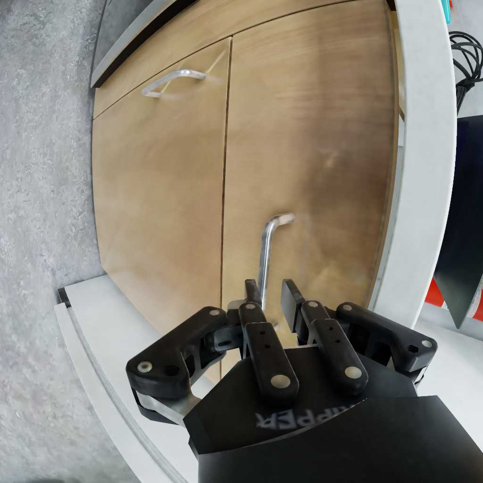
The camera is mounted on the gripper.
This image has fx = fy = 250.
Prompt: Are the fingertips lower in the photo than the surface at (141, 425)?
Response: no

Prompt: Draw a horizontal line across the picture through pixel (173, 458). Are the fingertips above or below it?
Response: above

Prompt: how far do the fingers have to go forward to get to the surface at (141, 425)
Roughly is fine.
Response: 3 inches

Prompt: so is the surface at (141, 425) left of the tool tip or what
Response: yes

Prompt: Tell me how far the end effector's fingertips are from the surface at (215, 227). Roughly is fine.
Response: 4 inches

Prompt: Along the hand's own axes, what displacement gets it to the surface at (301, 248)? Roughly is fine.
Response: right 1 inch; up 1 inch; forward 1 inch

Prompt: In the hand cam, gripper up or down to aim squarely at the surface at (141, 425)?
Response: down

